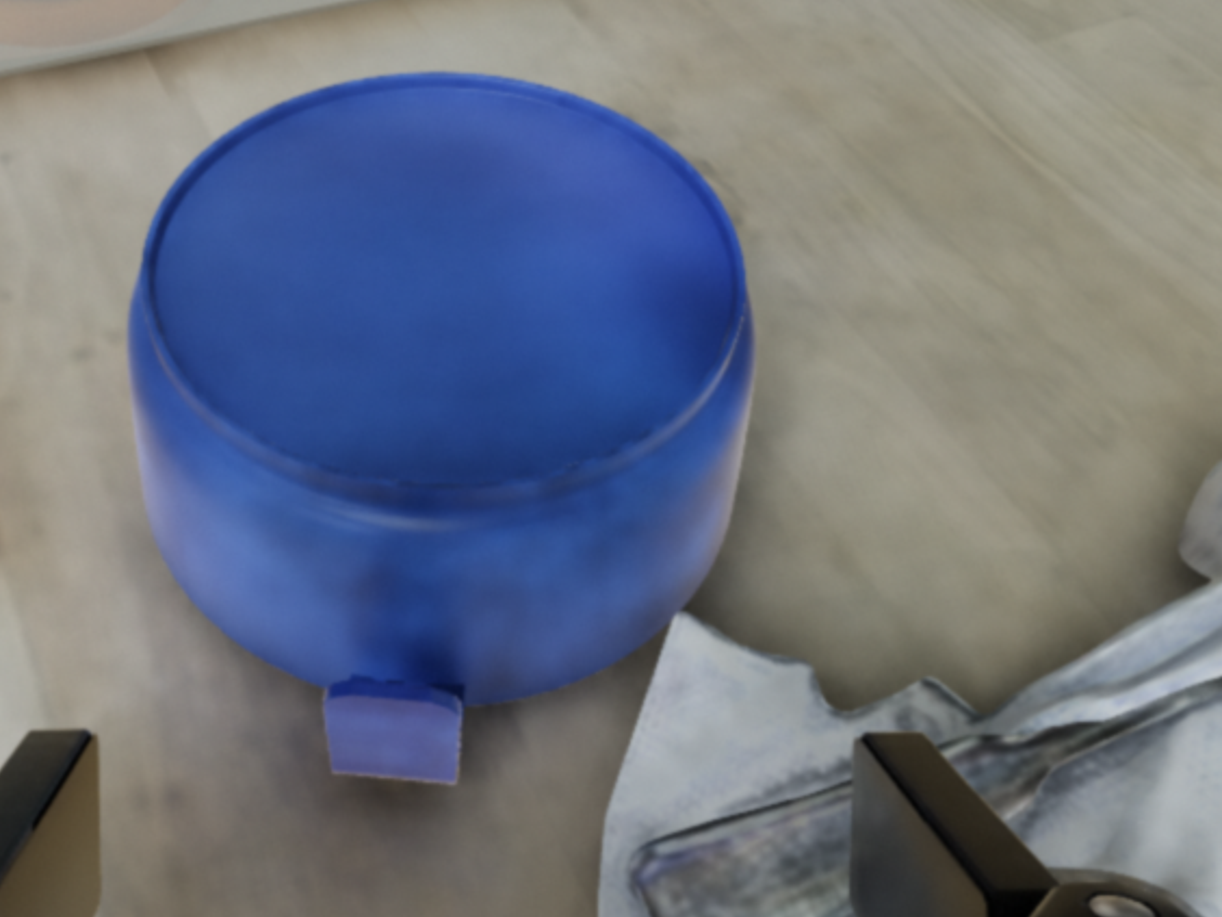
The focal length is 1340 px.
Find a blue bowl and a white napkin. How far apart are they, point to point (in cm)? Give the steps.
Blue bowl: at (544, 465), depth: about 18.6 cm
White napkin: at (772, 714), depth: about 20.2 cm
Difference in the image plane: about 5.3 cm
Depth difference = 20.2 - 18.6 = 1.6 cm
Total distance = sqrt(difference in the image plane^2 + depth difference^2) = sqrt(5.3^2 + 1.6^2) = 5.5 cm
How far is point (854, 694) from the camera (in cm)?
21.3
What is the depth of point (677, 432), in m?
0.193
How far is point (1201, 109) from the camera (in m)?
0.318
